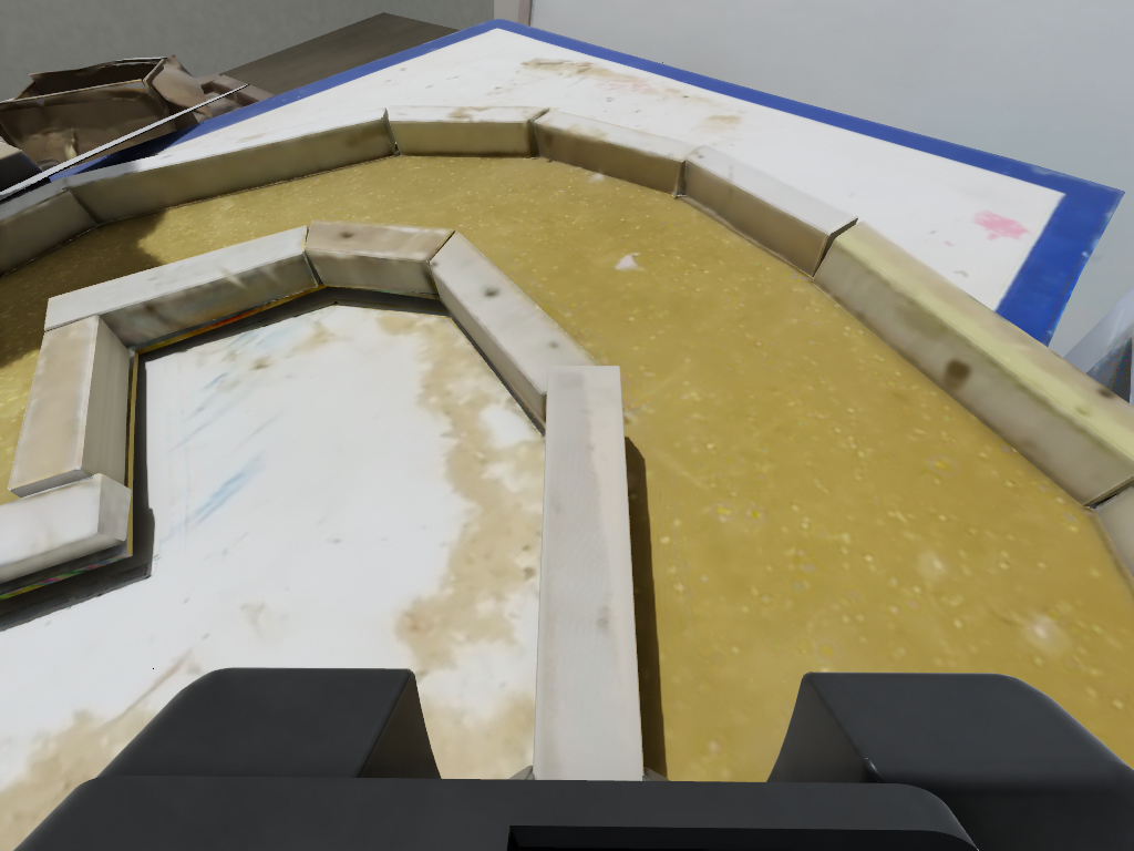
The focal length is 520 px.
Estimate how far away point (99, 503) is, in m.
0.20
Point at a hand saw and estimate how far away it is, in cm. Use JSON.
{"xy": [124, 139], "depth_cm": 41.4}
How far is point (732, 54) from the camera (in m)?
0.92
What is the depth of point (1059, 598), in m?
0.18
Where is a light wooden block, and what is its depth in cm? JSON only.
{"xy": [589, 738], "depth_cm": 12.7}
